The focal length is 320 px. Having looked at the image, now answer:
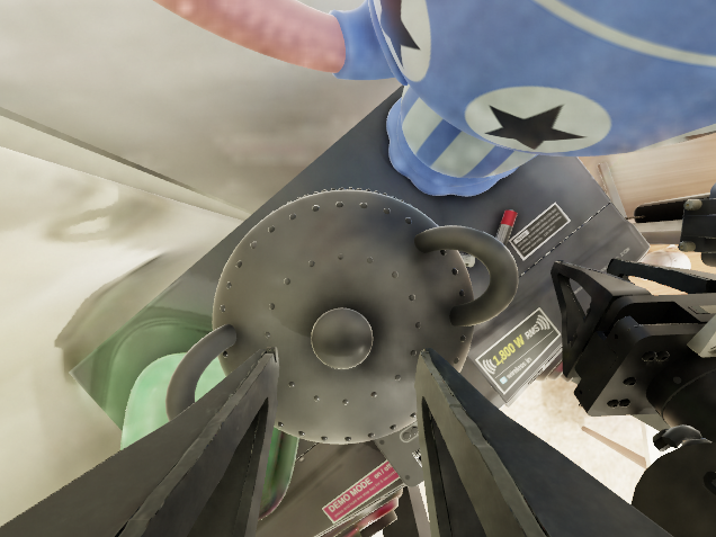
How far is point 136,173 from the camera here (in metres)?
0.51

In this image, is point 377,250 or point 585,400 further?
point 585,400

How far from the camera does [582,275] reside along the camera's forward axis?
20.4 cm

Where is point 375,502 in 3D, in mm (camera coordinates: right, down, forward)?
(16, 213, 288)

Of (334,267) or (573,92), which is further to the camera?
(334,267)

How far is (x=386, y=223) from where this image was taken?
0.430 feet

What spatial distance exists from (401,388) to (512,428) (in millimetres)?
76

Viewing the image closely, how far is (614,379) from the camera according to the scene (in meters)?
0.16

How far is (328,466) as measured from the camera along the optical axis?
0.924 ft

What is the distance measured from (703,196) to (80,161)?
987 mm

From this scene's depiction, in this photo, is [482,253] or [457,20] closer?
[457,20]

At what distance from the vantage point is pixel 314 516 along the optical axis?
0.28 meters

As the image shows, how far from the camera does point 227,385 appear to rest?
0.238 feet

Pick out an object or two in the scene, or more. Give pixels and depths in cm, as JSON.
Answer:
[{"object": "battery", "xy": [508, 222], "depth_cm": 26.7}]

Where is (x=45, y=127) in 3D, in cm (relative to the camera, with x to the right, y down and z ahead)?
(-38.0, -17.1, 38.5)

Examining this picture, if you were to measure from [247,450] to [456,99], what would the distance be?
11.4 cm

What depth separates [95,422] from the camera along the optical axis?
0.33 metres

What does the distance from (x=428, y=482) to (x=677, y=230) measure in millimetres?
582
